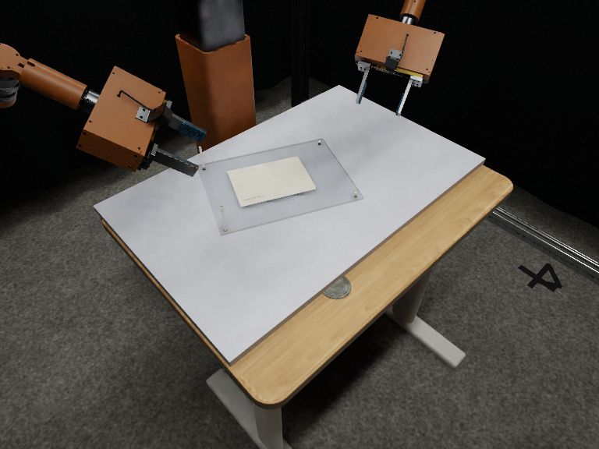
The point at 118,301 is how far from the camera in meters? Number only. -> 1.62
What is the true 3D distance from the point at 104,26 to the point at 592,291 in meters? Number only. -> 2.09
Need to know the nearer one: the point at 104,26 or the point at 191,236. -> point at 191,236
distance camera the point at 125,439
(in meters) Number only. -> 1.29
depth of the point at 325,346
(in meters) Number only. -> 0.76
